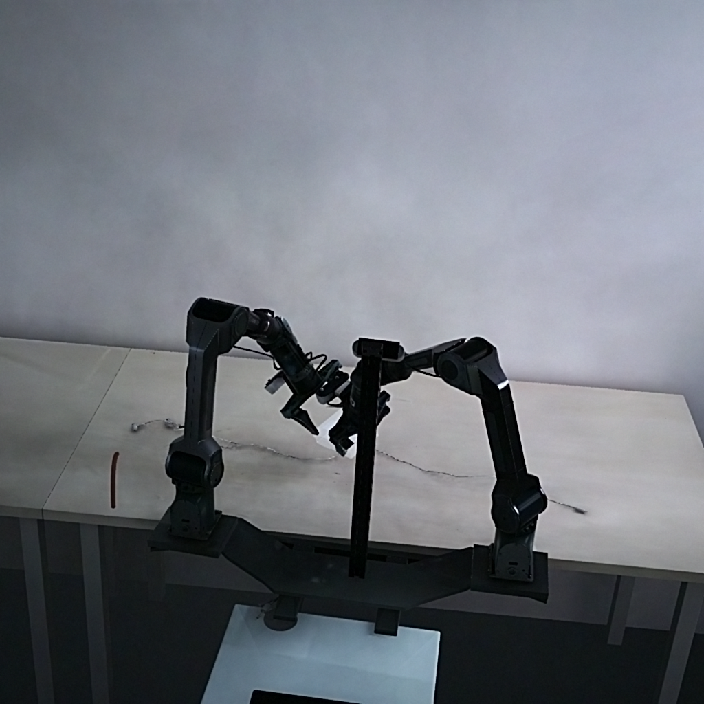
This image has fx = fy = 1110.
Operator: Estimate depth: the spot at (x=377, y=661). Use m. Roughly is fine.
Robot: approx. 1.9 metres
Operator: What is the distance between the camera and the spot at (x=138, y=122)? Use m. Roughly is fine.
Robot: approx. 2.6 metres
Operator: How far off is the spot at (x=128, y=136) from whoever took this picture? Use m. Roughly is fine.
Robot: approx. 2.6 metres
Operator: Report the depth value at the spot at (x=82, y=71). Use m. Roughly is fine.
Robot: approx. 2.5 metres
